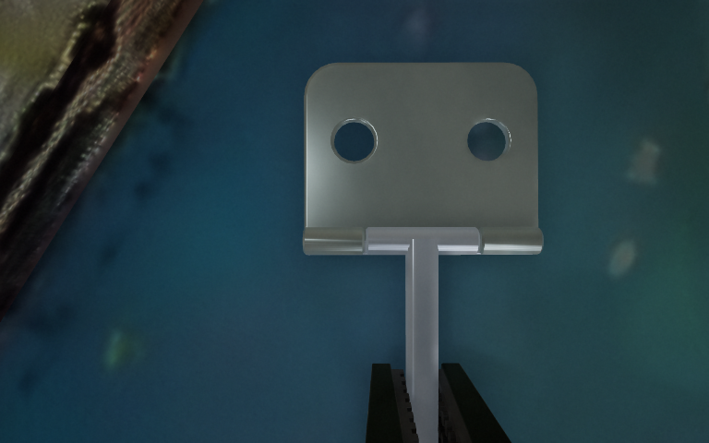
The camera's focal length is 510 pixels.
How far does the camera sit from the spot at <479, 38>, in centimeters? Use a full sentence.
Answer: Measured from the camera, the spot at <479, 38> is 15.2 centimeters away.
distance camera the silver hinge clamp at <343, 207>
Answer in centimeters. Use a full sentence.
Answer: The silver hinge clamp at <343, 207> sits 12.0 centimeters from the camera.
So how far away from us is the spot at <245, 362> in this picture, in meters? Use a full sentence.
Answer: The range from the camera to the spot at <245, 362> is 0.151 meters.
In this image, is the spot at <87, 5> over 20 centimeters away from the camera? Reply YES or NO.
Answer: NO.
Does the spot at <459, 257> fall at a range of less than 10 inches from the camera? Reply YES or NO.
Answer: YES.
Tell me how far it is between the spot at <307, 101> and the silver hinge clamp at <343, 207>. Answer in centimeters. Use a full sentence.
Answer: Between the spot at <307, 101> and the silver hinge clamp at <343, 207>, the distance is 2.6 centimeters.
